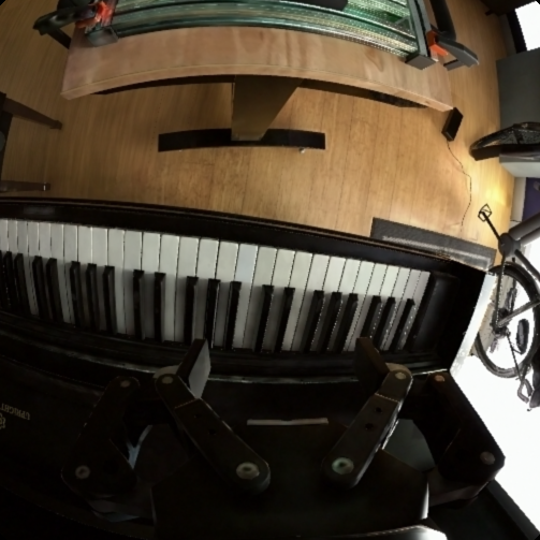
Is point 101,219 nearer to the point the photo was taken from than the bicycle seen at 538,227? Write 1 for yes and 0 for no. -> 1
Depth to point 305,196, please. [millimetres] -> I'd say 1057 millimetres.
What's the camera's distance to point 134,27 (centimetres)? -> Close to 20.0 centimetres.
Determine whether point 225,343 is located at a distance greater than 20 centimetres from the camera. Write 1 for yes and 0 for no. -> 1
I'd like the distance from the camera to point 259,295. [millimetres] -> Maybe 332 millimetres.
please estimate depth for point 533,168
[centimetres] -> Its depth is about 96.0 centimetres.
